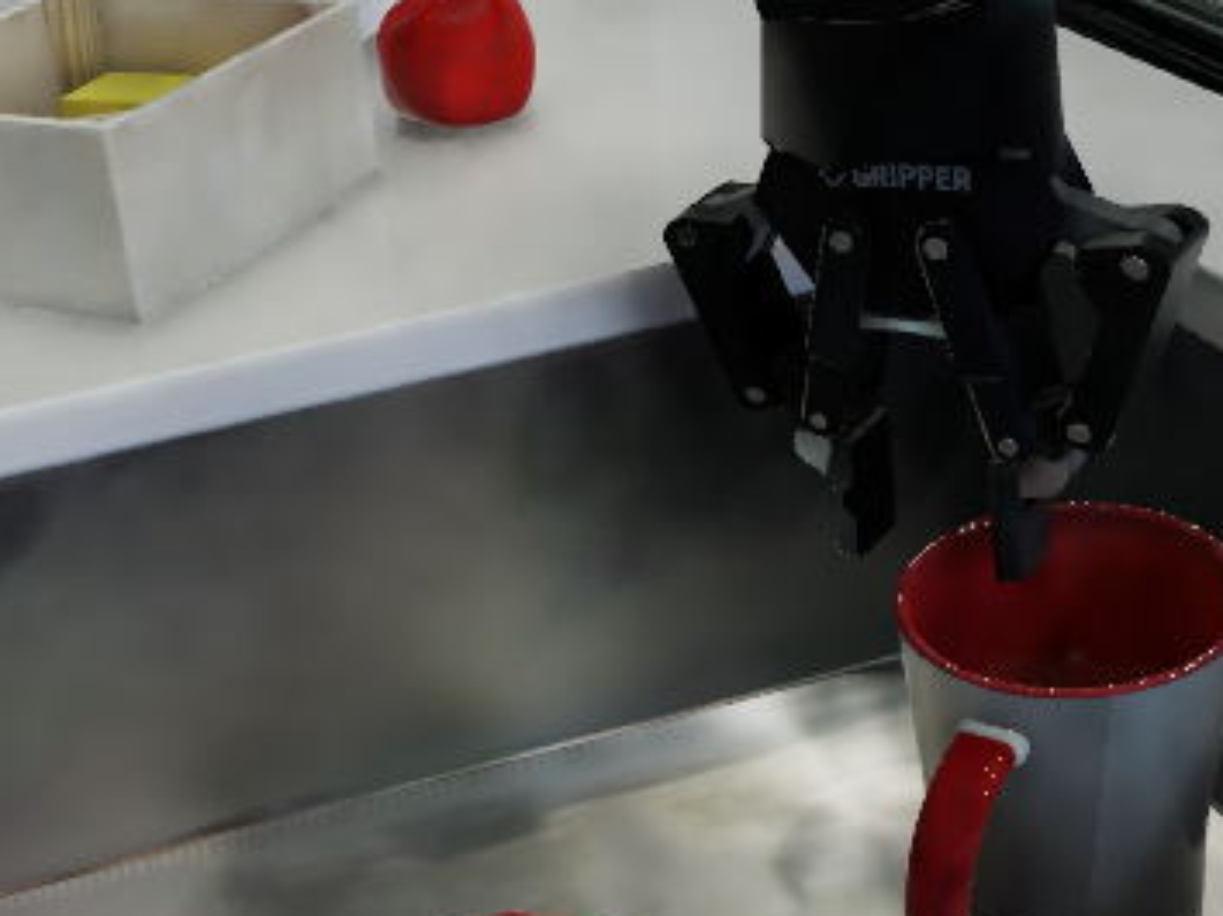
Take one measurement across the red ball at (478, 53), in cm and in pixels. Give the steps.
Actual span ≈ 5.8 cm
Edge pixels: (377, 53), (535, 53)
Apparent span = 535 − 377 = 158 px
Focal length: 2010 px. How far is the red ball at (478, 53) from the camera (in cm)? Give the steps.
Depth = focal length × actual span ÷ apparent span = 2010 × 5.8 ÷ 158 = 73.8 cm
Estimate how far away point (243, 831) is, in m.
0.66
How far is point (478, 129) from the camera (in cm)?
73.3
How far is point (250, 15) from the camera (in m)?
0.69
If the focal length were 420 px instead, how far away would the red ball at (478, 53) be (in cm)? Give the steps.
Depth = focal length × actual span ÷ apparent span = 420 × 5.8 ÷ 158 = 15.4 cm
